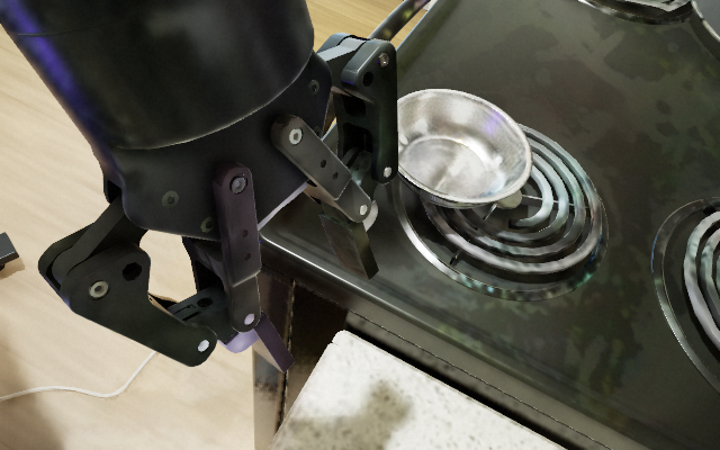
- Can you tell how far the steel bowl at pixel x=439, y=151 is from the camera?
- ~43.0 centimetres
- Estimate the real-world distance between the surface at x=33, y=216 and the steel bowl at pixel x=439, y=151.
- ~139.7 centimetres
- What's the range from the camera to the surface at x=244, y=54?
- ~12.6 centimetres
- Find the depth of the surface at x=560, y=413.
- ~34.6 centimetres
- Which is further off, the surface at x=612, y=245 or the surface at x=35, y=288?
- The surface at x=35, y=288
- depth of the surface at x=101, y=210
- ~149.4 centimetres
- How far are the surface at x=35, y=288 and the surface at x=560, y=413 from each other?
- ~136.6 centimetres
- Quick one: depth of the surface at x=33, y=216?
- ~145.2 centimetres
